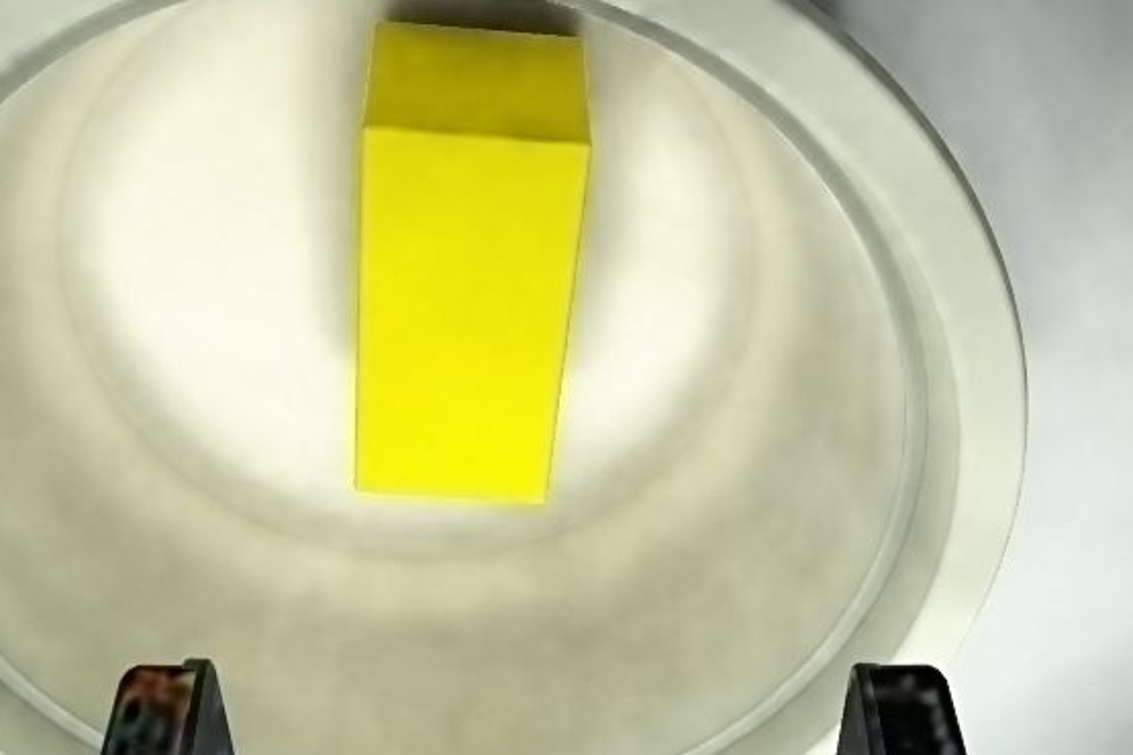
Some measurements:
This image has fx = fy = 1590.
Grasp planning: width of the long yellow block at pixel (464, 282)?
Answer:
2.8 centimetres
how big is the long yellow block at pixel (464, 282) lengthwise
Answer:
6.3 centimetres
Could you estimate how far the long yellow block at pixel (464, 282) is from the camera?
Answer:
20.5 centimetres
